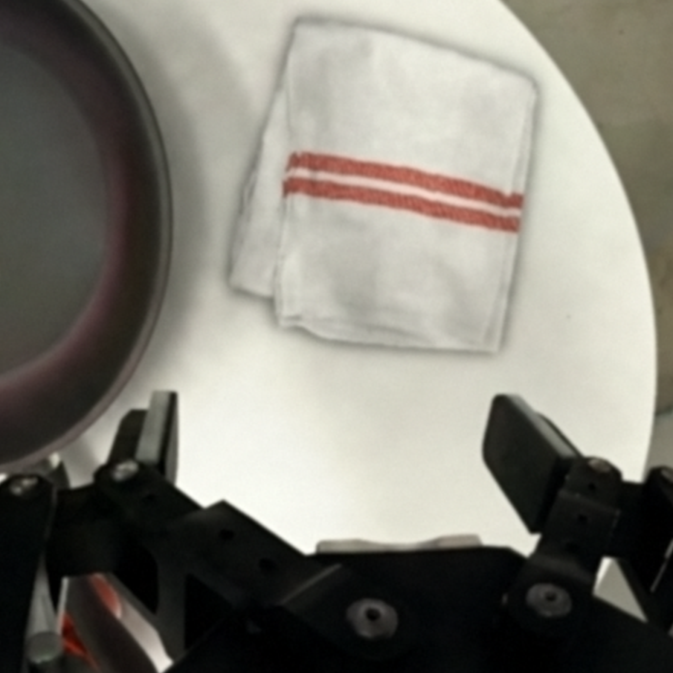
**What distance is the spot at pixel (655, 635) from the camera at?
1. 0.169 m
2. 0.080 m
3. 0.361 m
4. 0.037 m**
2. 0.080 m

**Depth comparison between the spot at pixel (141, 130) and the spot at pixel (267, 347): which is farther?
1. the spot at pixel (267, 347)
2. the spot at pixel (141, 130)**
1. the spot at pixel (267, 347)

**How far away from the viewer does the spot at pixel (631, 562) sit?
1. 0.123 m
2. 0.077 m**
1. 0.123 m

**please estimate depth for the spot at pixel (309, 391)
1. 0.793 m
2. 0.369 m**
2. 0.369 m

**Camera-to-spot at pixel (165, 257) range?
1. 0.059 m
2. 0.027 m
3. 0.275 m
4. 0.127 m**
3. 0.275 m

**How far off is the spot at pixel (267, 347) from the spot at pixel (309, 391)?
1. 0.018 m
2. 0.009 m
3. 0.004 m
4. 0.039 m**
4. 0.039 m

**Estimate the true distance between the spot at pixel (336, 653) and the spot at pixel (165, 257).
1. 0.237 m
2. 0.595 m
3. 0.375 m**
1. 0.237 m

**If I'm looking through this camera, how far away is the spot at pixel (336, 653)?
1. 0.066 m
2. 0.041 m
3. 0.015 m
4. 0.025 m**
1. 0.066 m

